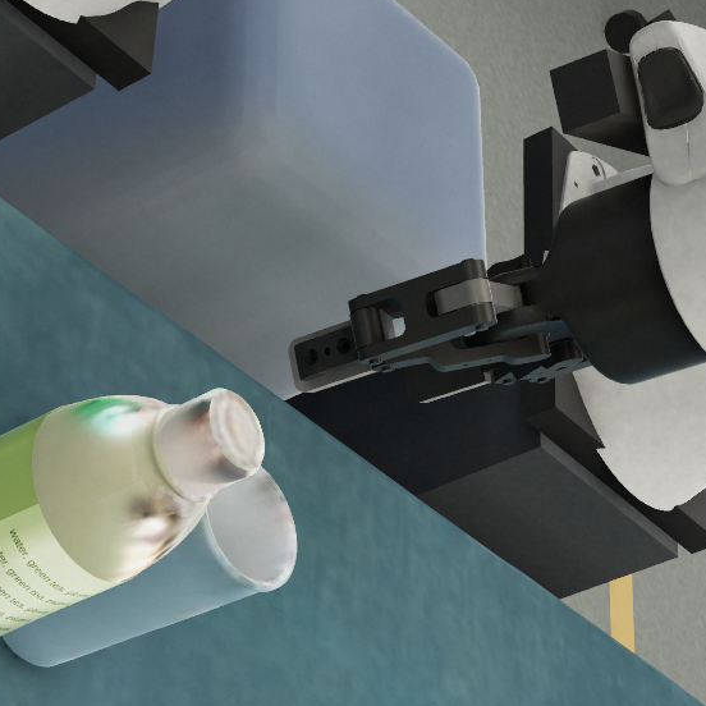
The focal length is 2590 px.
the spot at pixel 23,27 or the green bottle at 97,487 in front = the green bottle at 97,487
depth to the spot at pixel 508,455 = 143 centimetres
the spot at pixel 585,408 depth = 143 centimetres
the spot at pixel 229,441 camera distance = 82 centimetres
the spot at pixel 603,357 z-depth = 98 centimetres
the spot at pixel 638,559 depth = 151 centimetres
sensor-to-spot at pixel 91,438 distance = 83 centimetres
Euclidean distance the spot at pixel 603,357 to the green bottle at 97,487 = 24 centimetres
